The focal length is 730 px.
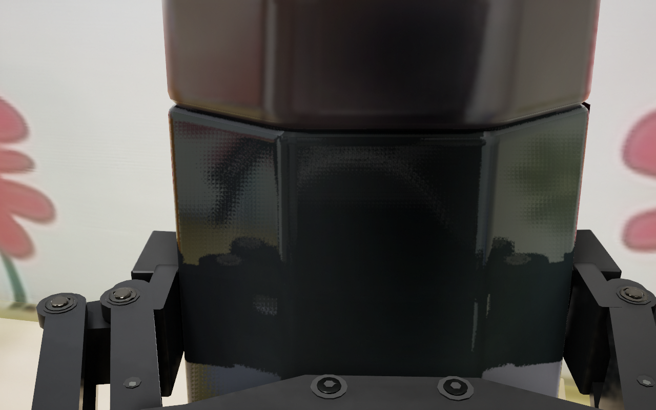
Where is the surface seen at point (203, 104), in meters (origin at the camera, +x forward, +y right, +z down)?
(0.112, -0.019, -0.016)

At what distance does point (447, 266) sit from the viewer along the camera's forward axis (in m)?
0.106

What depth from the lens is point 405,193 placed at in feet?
0.338

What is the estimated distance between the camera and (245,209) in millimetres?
111

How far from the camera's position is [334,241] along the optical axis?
0.346 ft

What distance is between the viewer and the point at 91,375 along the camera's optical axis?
0.123 m

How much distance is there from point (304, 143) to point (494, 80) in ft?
0.089

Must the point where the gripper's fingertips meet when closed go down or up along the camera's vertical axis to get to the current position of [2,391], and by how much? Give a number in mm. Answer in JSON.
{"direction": "down", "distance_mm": 48}

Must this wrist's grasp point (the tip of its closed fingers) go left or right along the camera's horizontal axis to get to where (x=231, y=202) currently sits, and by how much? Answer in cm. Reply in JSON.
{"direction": "left", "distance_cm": 2.3}

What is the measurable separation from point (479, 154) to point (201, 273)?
51mm

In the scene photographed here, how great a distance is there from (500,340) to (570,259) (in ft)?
0.073

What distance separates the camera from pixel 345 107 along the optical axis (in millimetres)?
99

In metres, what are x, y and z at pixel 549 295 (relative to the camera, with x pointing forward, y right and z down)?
(0.124, 0.038, 0.015)

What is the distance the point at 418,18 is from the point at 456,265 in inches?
1.40

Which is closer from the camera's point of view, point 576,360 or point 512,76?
point 512,76

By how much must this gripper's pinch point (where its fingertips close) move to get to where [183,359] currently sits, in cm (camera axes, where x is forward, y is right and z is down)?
(8.9, -5.6, 4.0)

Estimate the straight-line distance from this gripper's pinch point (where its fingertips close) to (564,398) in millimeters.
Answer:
105

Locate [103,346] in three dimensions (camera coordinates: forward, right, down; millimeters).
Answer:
(120, -37, 23)

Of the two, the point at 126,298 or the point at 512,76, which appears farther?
the point at 126,298

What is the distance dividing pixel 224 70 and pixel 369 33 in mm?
23

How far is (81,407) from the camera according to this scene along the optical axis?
0.099 m

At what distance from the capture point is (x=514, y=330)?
0.118 m

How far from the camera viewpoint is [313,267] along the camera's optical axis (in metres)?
0.107

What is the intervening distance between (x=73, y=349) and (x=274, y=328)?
3.0 cm
